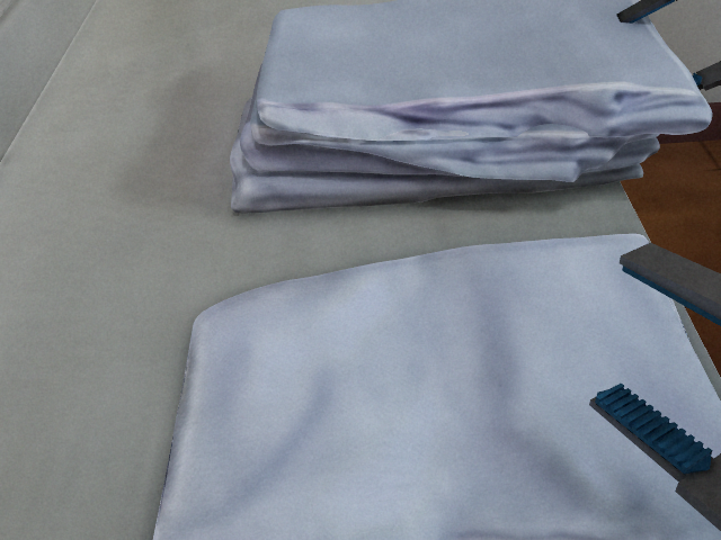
Question: Next, the distance between the spot at x=402, y=106 and the folded cloth at x=364, y=65. Give it in millimetres.
Answer: About 75 mm.

Question: how far away is the folded cloth at x=364, y=65 from the camera in this shot
Give it in millimetres.
Answer: About 528 mm.

Question: does the spot at x=402, y=106 sit further than 200 mm away from the lens
Answer: Yes.

Question: Which sits further from the lens, the spot at x=372, y=88 or the spot at x=568, y=422?
Answer: The spot at x=372, y=88.

Question: is the camera less than 1000 mm away from the spot at x=131, y=132
Answer: Yes.

